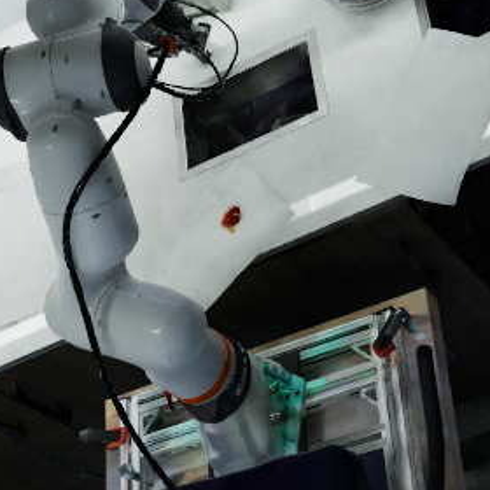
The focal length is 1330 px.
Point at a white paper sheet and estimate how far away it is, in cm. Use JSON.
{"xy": [413, 154], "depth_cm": 203.4}
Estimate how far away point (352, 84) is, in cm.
215.2
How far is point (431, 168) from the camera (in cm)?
200.7
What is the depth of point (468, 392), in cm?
265.5
